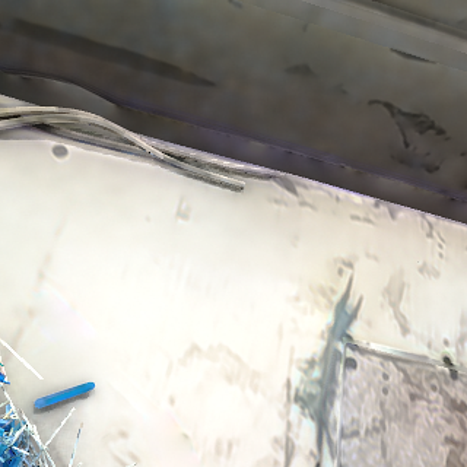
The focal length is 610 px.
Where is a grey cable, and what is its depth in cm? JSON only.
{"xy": [102, 143], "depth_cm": 48.5}
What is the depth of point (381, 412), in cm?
42.4
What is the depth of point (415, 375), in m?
0.449
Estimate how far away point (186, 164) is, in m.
0.498
